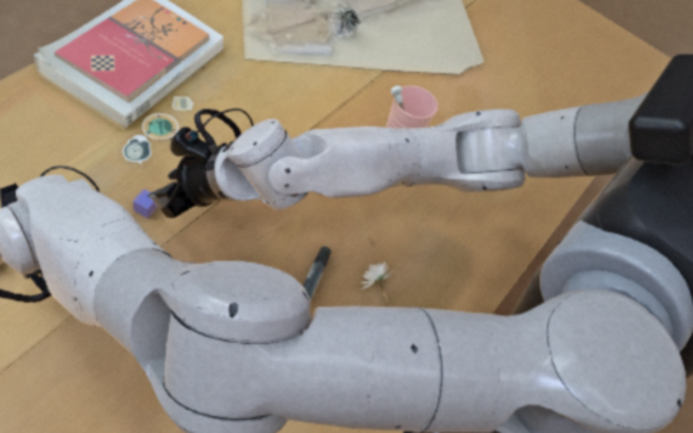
(1) How far does the spot at (428, 10) sit from the oval sticker at pixel (161, 125) in mm?
Solution: 695 millimetres
(2) Tell me how far into the scene the oval sticker at pixel (161, 125) sits, measured from the camera. In mm, please.
Solution: 1184 millimetres
(3) how about the spot at (109, 30), is it farther than 3000 millimetres from the camera
(Y/N)
Solution: N
(4) In this picture, how far from the camera is the spot at (311, 287) in mm?
Solution: 1046 millimetres
(5) Length of the straight line joining the spot at (109, 30) and the spot at (126, 58) in mm?
Solution: 77 millimetres
(6) Distance from the spot at (311, 287) to the spot at (480, 139) in mm?
Solution: 338 millimetres
(7) closest to cam between the spot at (367, 311) and the spot at (428, 10)?
Solution: the spot at (367, 311)
